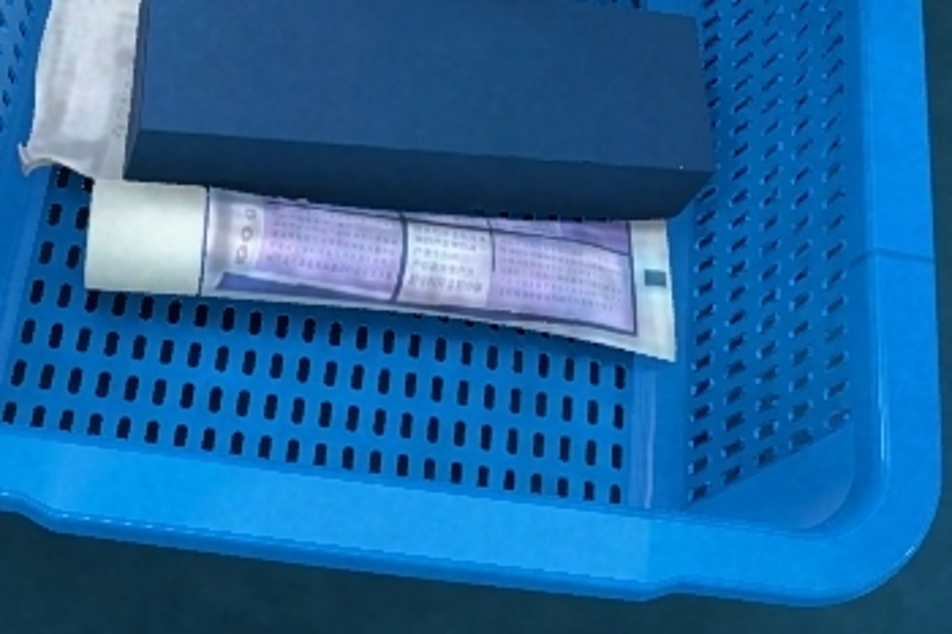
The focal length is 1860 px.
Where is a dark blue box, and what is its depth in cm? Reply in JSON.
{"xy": [303, 53], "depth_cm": 50.7}
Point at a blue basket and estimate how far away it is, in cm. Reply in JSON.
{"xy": [830, 531], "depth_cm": 41.4}
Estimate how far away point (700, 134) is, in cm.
53.5
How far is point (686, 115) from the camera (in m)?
0.54
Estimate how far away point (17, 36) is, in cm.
51.7
